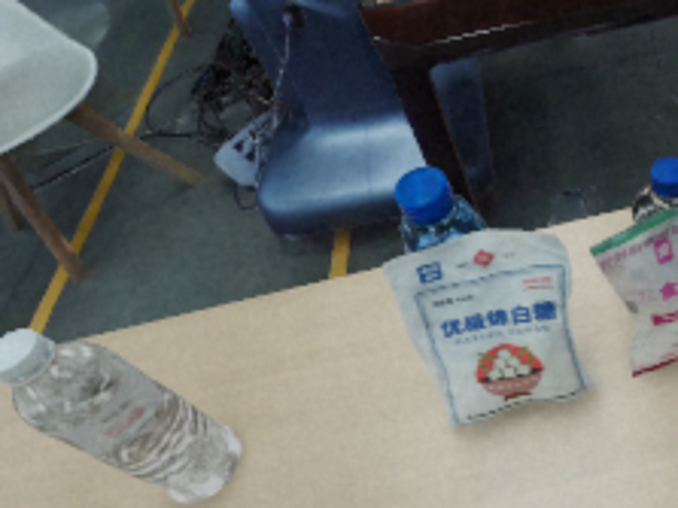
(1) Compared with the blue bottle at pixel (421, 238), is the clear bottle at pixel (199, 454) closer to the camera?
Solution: no
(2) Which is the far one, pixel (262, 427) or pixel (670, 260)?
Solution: pixel (262, 427)
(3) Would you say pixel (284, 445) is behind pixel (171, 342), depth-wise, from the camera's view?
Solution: no
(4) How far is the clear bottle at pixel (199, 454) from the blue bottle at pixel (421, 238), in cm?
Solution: 26.1 cm
